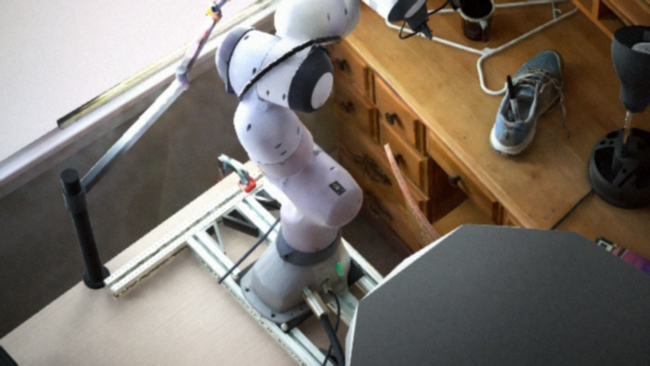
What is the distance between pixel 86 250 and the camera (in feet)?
14.403

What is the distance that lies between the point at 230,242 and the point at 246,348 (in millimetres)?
248

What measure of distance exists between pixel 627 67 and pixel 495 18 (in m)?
0.736

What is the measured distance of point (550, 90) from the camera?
464.9cm

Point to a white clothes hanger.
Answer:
(490,51)

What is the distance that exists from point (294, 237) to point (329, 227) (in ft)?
0.513

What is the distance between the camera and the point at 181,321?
4443mm

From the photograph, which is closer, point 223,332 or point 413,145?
point 223,332

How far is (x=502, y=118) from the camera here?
14.945ft

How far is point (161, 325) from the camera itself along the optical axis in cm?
444.0

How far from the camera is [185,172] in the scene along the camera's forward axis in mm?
5065

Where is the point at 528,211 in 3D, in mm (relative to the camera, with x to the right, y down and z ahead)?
(413, 59, 4549)

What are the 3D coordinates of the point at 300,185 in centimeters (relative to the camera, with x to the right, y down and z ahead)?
(-4.6, 0.5, 412.8)

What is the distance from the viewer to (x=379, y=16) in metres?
4.843

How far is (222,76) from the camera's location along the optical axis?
392.6 centimetres

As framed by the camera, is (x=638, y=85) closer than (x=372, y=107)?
Yes

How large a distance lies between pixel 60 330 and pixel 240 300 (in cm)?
36.1

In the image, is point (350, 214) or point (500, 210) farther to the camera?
point (500, 210)
